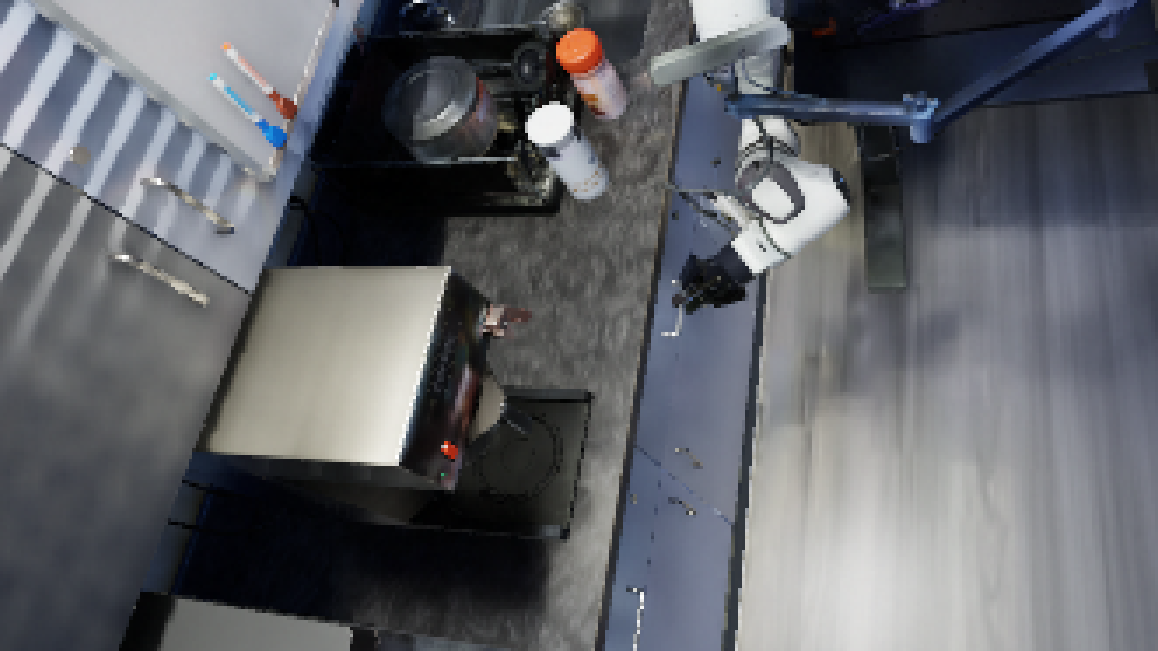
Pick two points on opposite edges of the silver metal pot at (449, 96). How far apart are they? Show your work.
Physical size: about 22.8 cm
Edge pixels: (381, 110), (524, 110)
Apparent size = 524 - 381 = 143 px
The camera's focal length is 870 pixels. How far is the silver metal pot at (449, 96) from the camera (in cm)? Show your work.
Depth = focal length * physical size / apparent size = 870 * 22.8 / 143 = 138.7 cm
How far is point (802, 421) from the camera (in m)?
2.098
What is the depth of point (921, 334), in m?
2.116
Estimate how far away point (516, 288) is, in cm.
145.2
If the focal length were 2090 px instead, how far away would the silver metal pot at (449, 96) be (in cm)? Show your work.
Depth = focal length * physical size / apparent size = 2090 * 22.8 / 143 = 333.2 cm
